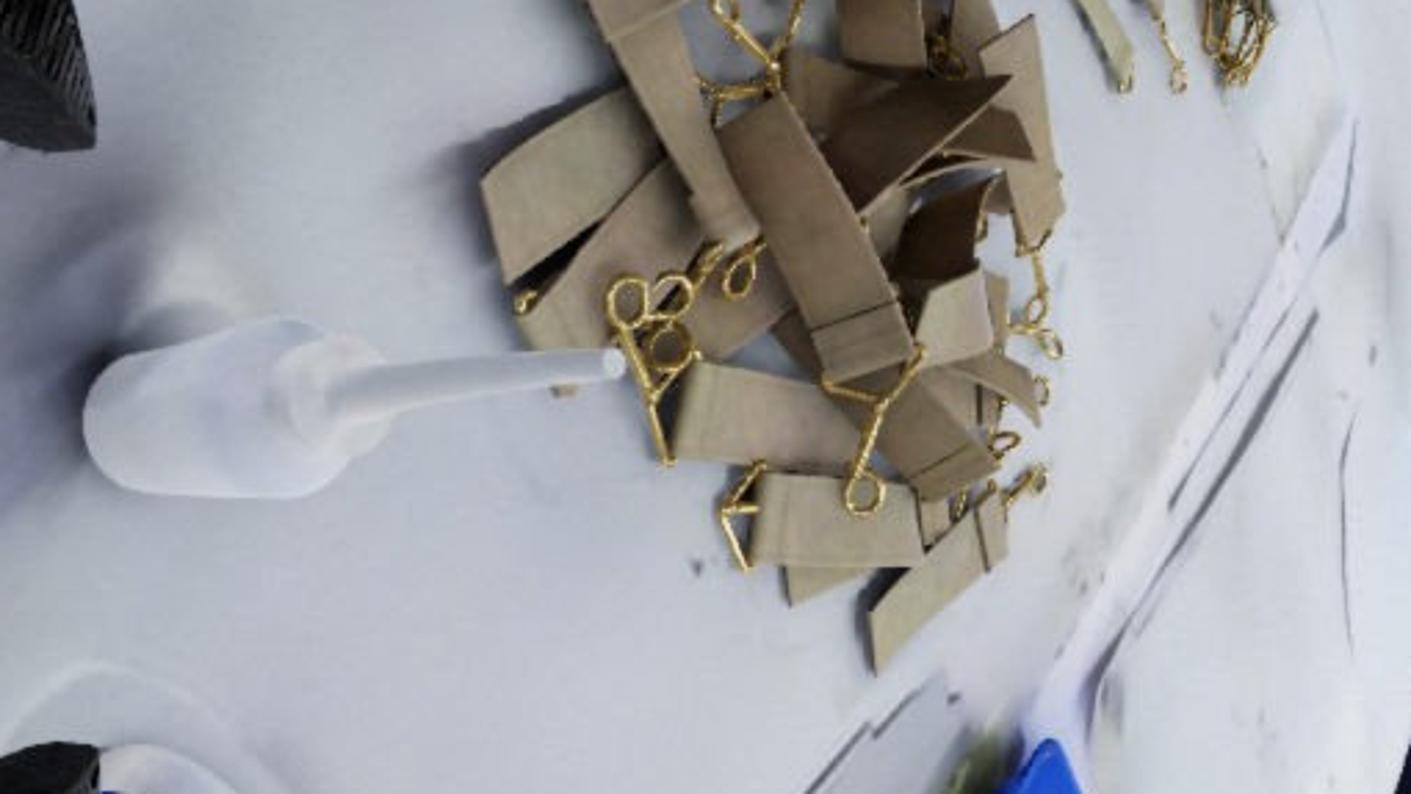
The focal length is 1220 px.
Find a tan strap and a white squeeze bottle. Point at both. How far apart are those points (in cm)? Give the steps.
Tan strap: pixel (681, 134), depth ≈ 39.2 cm
White squeeze bottle: pixel (189, 421), depth ≈ 22.5 cm
Difference across the image ≈ 14.9 cm
Depth difference = 39.2 - 22.5 = 16.7 cm
Total distance = sqrt(difference across the image^2 + depth difference^2) = sqrt(14.9^2 + 16.7^2) = 22.4 cm
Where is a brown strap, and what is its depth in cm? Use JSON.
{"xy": [1022, 59], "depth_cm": 45.8}
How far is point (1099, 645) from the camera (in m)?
0.622
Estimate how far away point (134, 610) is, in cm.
29.7
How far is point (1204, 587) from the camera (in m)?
0.725
